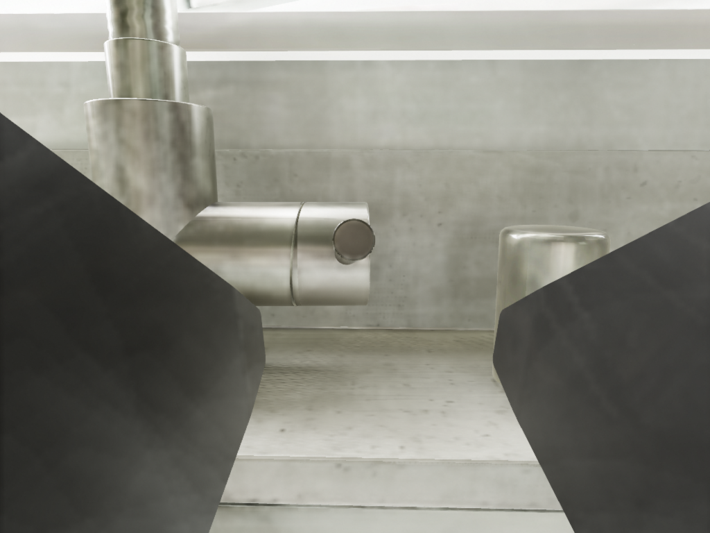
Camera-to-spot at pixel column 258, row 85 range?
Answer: Around 0.246 metres.
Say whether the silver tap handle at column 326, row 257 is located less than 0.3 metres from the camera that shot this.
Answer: Yes.
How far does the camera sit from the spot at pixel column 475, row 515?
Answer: Around 0.150 metres.
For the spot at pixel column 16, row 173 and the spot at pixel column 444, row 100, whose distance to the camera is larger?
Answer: The spot at pixel column 444, row 100.
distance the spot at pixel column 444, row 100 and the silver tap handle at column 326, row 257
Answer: Around 0.127 metres.
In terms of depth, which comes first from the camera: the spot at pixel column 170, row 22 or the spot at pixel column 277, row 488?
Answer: The spot at pixel column 277, row 488.
